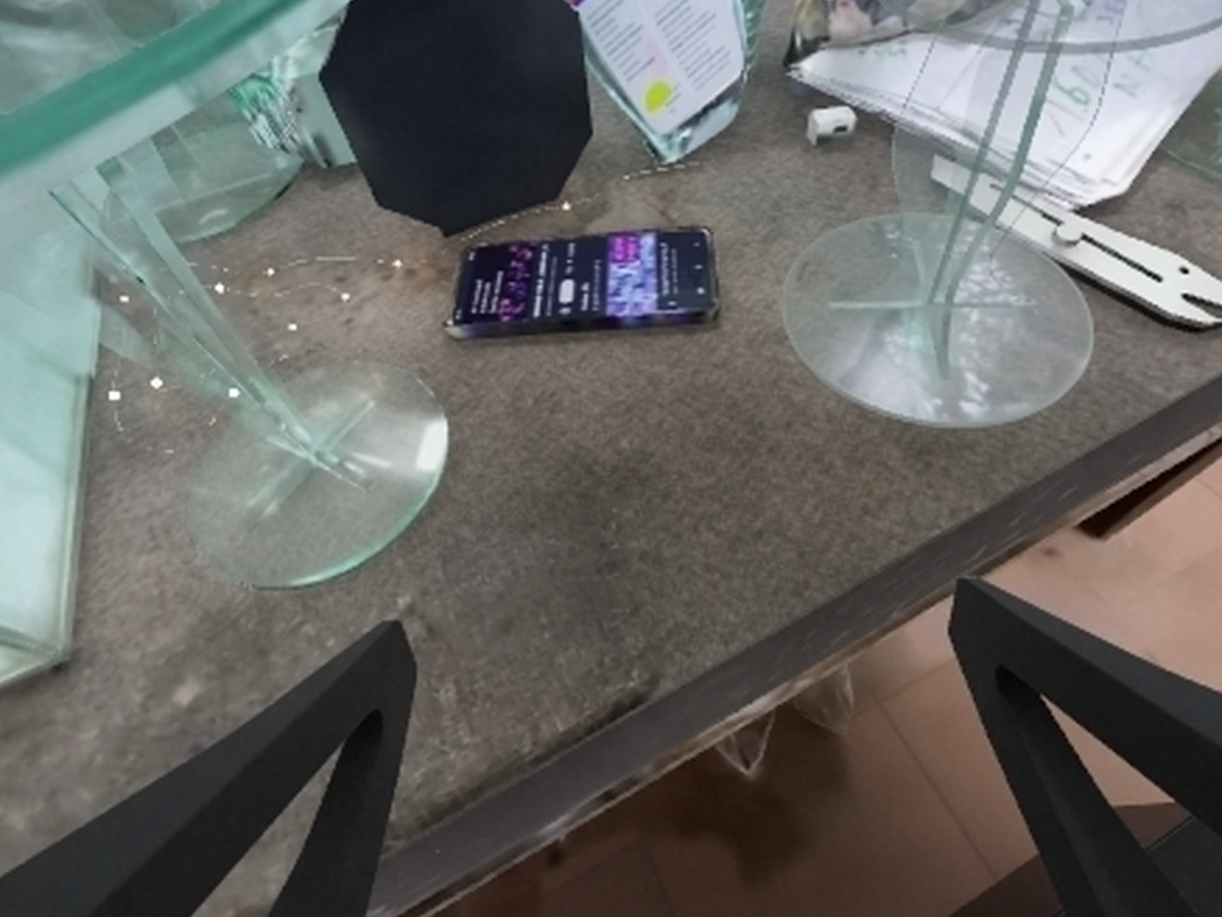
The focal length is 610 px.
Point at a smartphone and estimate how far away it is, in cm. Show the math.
Location: (532, 289)
Edge pixels: (450, 294), (718, 273)
Span in the image = √((718 - 450)² + (294 - 273)²) = 269 px
Physical span ≈ 15.4 cm
Depth = focal length × physical span / span in the image = 610 × 15.4 / 269 = 34.9 cm
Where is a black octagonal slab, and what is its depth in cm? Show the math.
Location: (459, 130)
Edge pixels: (343, 131), (584, 48)
Span in the image = √((584 - 343)² + (131 - 48)²) = 255 px
Physical span ≈ 14.2 cm
Depth = focal length × physical span / span in the image = 610 × 14.2 / 255 = 34.0 cm
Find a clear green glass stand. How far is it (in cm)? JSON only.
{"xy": [966, 124], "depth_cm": 24.0}
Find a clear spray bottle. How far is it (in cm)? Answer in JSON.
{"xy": [664, 79], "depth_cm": 38.6}
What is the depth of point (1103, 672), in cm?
7.3
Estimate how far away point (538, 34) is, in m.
0.33
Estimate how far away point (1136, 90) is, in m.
0.36
